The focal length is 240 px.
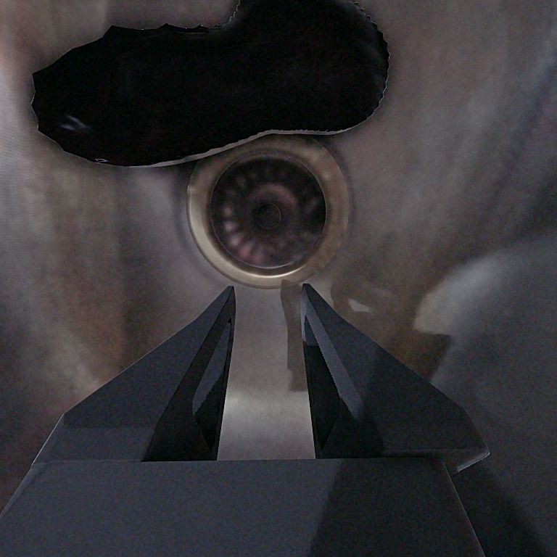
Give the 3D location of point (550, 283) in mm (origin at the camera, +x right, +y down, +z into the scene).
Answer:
(146, 3, 131)

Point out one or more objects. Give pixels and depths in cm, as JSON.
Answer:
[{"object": "steel drain strainer", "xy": [252, 204], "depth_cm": 16.8}]

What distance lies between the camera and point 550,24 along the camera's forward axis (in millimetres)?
115

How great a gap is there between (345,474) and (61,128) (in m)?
0.168

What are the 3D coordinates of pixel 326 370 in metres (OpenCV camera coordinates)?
(0.019, 0.036, 0.097)

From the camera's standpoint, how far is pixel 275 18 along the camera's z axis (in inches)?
4.10

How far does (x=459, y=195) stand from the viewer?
0.150 meters

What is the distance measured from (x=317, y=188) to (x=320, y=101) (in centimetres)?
4.7

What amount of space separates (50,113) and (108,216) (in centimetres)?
5.3

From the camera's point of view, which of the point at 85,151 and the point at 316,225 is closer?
the point at 85,151

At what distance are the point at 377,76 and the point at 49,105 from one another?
0.155 m

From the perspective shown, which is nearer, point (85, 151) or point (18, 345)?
point (85, 151)

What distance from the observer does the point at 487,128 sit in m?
0.136

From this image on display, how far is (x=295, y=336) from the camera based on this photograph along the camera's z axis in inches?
7.56

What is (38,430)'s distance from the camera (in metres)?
0.151

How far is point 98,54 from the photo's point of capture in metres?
0.105

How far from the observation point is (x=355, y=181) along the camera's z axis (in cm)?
15.1

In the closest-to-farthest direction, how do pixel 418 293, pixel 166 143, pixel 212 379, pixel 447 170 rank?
pixel 212 379
pixel 166 143
pixel 447 170
pixel 418 293
